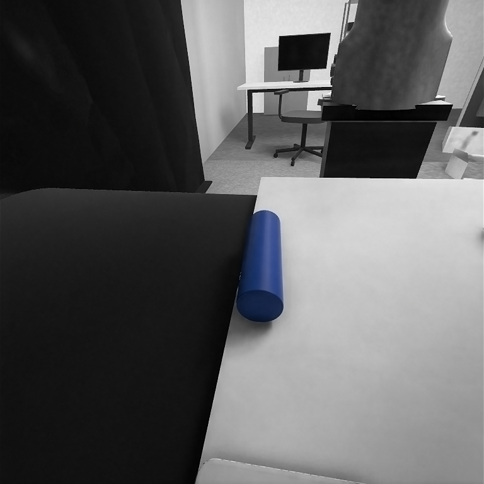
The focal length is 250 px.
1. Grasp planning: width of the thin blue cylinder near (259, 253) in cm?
1.4 cm.
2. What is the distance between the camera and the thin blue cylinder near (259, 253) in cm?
8.7 cm.
